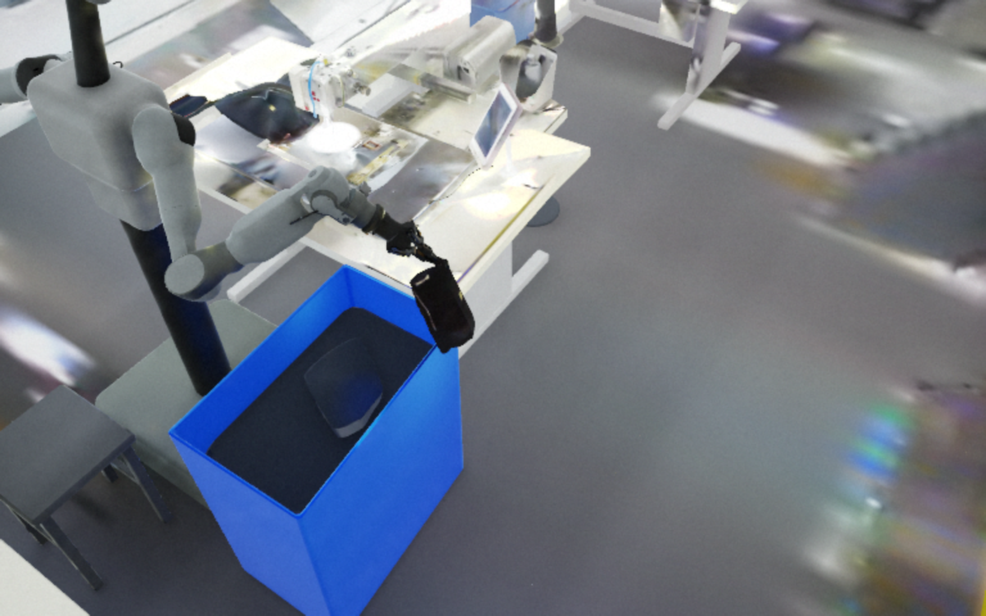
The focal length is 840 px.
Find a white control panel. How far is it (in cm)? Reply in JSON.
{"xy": [498, 122], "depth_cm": 251.4}
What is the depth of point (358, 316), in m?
2.458
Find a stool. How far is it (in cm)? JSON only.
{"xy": [35, 447], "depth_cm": 235.3}
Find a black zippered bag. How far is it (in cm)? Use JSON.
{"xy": [435, 285], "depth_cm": 199.2}
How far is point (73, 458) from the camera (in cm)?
232.5
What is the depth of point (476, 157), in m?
2.598
